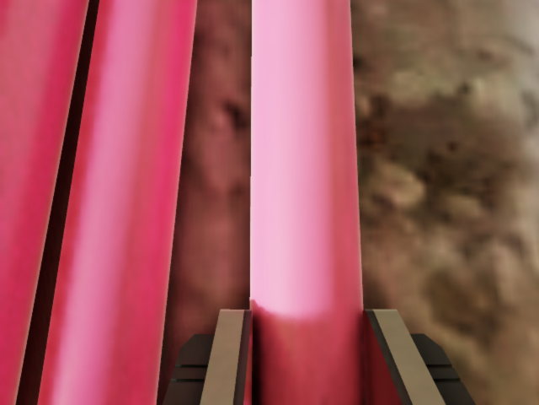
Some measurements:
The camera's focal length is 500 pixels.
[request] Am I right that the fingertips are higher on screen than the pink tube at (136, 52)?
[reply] no
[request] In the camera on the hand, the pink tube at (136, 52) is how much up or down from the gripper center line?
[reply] 61 mm up
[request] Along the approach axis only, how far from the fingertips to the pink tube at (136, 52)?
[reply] around 33 mm
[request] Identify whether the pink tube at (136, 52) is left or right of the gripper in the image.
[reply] left
